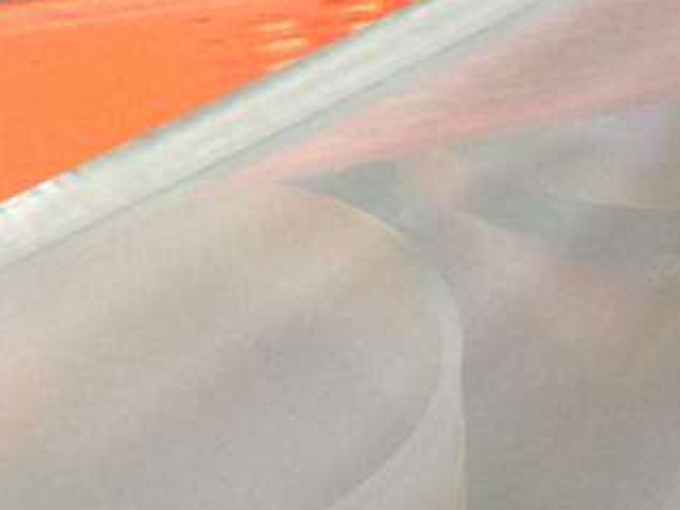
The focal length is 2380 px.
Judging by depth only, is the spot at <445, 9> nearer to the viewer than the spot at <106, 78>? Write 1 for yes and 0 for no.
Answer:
1
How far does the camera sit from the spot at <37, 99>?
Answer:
Its depth is about 567 mm.
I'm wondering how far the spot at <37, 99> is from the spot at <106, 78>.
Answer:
Just about 18 mm.
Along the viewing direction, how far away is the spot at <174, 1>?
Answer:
Estimated at 599 mm.
